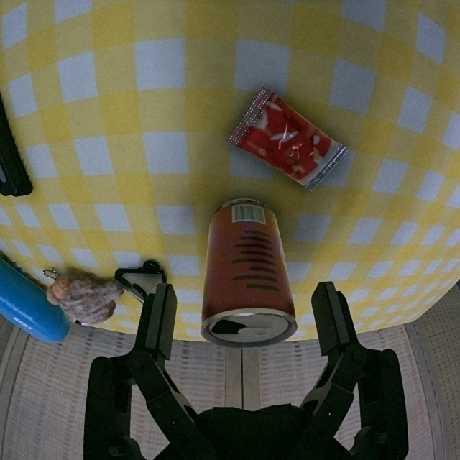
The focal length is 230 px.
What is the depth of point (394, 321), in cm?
34.5
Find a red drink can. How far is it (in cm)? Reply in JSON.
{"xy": [257, 272], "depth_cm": 10.8}
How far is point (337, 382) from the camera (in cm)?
7.3
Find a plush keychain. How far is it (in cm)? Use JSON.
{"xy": [88, 304], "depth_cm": 20.2}
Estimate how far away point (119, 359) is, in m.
0.08
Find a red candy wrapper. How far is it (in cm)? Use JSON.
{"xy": [269, 138], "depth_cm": 11.0}
